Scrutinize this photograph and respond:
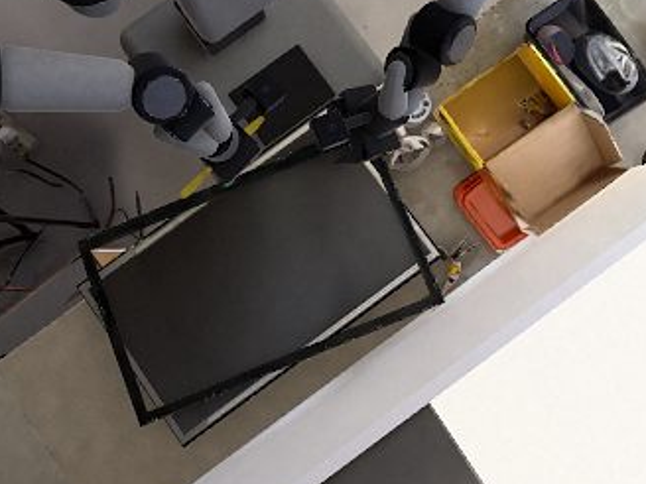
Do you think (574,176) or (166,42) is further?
(166,42)

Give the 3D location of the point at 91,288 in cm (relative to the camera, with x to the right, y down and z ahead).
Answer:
(-35.5, 7.0, 91.1)

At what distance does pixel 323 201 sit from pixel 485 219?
0.263 meters

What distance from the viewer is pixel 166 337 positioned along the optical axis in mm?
906

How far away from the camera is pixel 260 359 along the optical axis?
0.903 m

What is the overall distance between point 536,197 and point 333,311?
366 millimetres

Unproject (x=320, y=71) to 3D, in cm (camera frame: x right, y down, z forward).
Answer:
(-0.6, -38.9, 132.4)

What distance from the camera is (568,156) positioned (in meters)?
0.929

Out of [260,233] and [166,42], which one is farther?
[166,42]

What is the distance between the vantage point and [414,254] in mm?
901

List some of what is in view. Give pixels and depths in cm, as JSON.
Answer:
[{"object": "open cardboard box", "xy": [522, 128], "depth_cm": 95.7}, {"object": "monitor panel", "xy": [300, 256], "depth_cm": 90.6}]

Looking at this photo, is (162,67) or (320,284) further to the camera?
(320,284)

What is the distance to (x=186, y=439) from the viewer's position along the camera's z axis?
2.959ft

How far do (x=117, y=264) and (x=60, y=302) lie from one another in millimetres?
470

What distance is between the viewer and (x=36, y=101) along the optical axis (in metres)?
0.539

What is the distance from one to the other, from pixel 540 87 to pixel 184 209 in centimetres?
60.6

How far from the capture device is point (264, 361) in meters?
0.903

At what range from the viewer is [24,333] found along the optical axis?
132.3 cm
